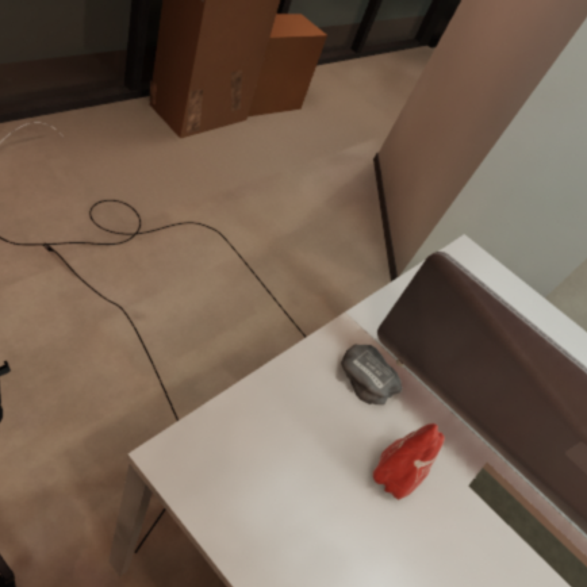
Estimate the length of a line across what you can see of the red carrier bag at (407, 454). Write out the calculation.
Actual span ≈ 9.4 cm
Opposite edges: (395, 442), (427, 474)
Span in the image = √((427 - 395)² + (474 - 442)²) = 45 px
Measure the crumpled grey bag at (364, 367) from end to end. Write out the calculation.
Actual span ≈ 15.6 cm
Opposite edges: (349, 347), (387, 398)
Span in the image = √((387 - 349)² + (398 - 347)²) = 64 px
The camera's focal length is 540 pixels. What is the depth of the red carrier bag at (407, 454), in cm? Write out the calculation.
Depth = focal length × actual span / span in the image = 540 × 9.4 / 45 = 112.8 cm
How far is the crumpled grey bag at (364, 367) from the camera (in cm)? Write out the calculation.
Depth = focal length × actual span / span in the image = 540 × 15.6 / 64 = 131.6 cm
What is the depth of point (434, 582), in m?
1.056
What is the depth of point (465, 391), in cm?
128.2
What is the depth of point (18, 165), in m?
2.513
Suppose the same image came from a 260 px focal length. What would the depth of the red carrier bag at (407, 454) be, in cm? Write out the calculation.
Depth = focal length × actual span / span in the image = 260 × 9.4 / 45 = 54.3 cm
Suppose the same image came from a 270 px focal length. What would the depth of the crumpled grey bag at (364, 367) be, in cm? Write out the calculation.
Depth = focal length × actual span / span in the image = 270 × 15.6 / 64 = 65.8 cm
